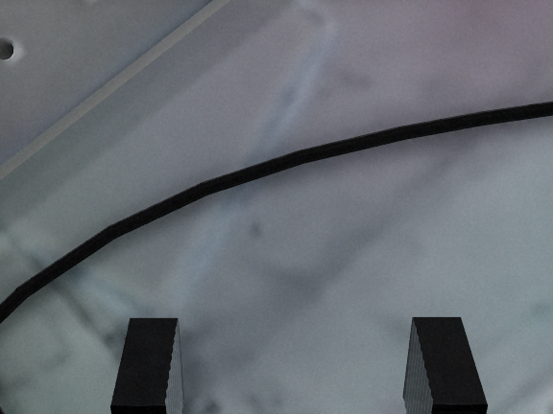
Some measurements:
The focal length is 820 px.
Taking depth into account, what's the distance between the spot at pixel (61, 266) and the spot at pixel (444, 396) in centimetres?
Answer: around 11.4 cm
Could you estimate how far the spot at pixel (146, 5) is from the camera in centimetres?
Answer: around 20.4 cm
What is the true 3D distance from the spot at pixel (25, 97) to the spot at pixel (161, 404) in centimetres?
Answer: around 11.1 cm
Which is the more distant of the spot at pixel (161, 404) and the spot at pixel (117, 85)?
Answer: the spot at pixel (117, 85)
Report the depth value at the spot at pixel (444, 396). [centimetres]
Answer: around 11.9 cm
depth of the spot at pixel (137, 345)
[centimetres]
Answer: around 12.7 cm
